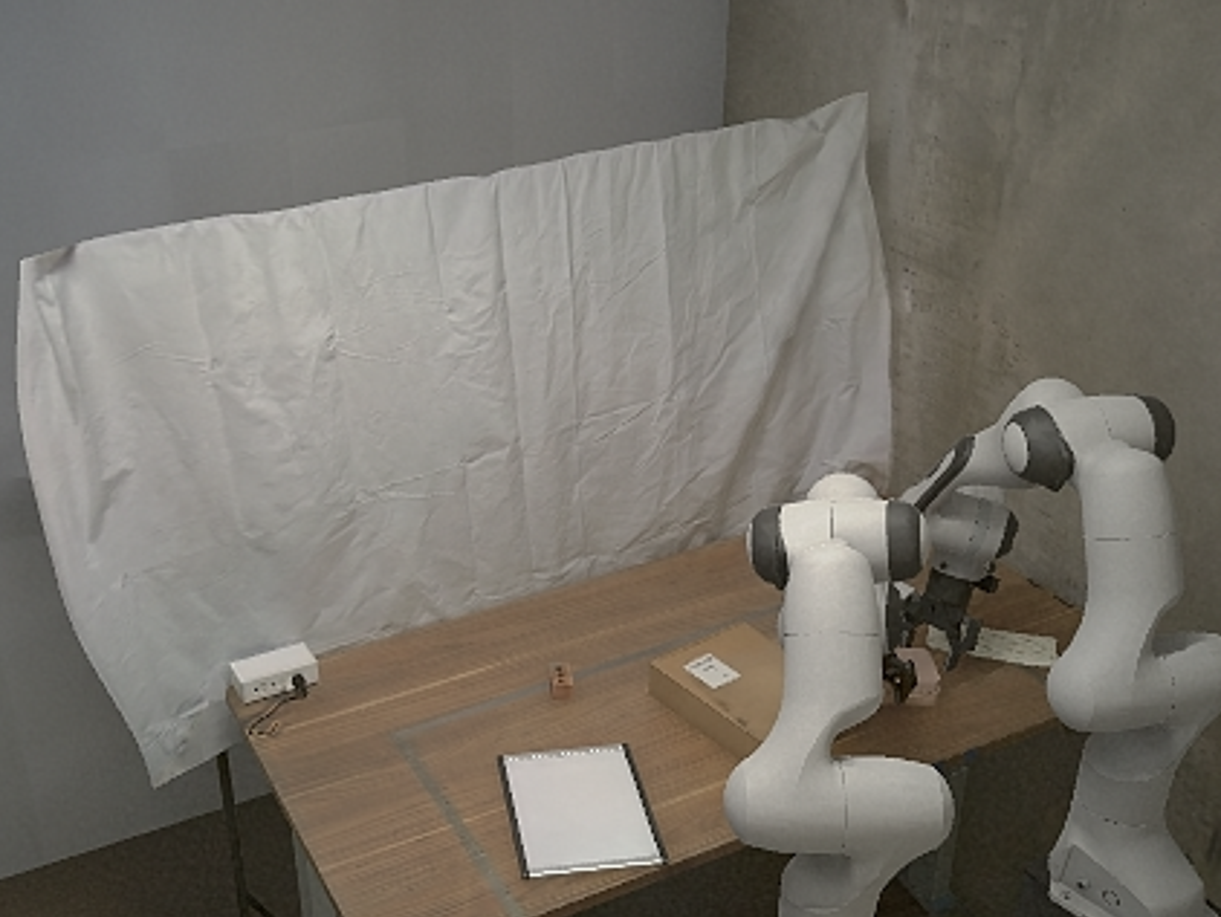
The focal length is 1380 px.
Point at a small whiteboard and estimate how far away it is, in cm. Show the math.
Position in the image: (571, 831)
Edges: (509, 818), (648, 804)
Size in the image = √((648 − 509)² + (818 − 804)²) = 140 px
True size ≈ 21.2 cm
Distance from the camera = focal length × true size ÷ size in the image = 1380 × 21.2 ÷ 140 = 209.0 cm
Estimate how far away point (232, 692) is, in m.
2.415
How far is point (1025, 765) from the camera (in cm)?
276.8
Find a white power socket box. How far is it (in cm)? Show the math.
Position in the image: (270, 666)
Edges: (243, 700), (317, 679)
Size in the image = √((317 − 243)² + (700 − 679)²) = 77 px
True size ≈ 13.4 cm
Distance from the camera = focal length × true size ÷ size in the image = 1380 × 13.4 ÷ 77 = 240.2 cm
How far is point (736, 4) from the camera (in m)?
3.115
